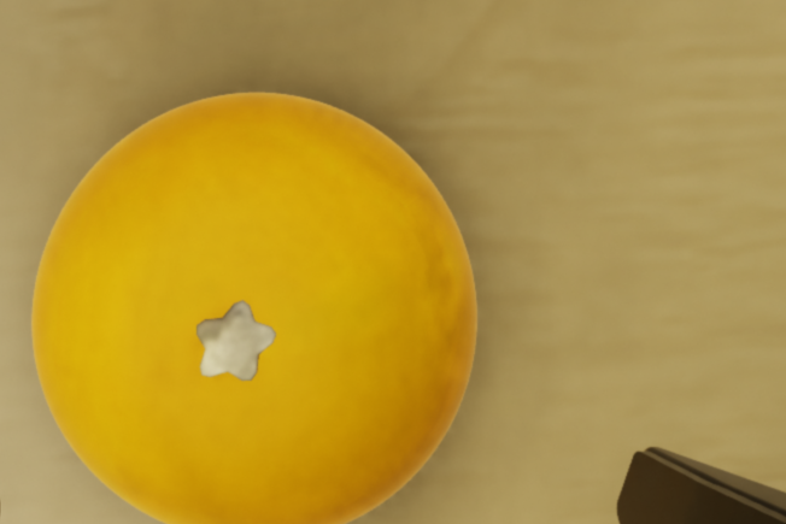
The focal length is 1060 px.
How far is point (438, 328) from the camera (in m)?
0.162
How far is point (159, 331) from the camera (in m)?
0.157
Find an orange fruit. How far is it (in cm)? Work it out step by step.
Position in the image: (304, 298)
Opposite edges: (97, 477), (414, 160)
Size in the image = sqrt((414 - 97)^2 + (477 - 160)^2) = 448 px
True size ≈ 7.1 cm
Depth = focal length * true size / size in the image = 1060 * 7.1 / 448 = 16.8 cm
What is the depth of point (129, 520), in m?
0.216
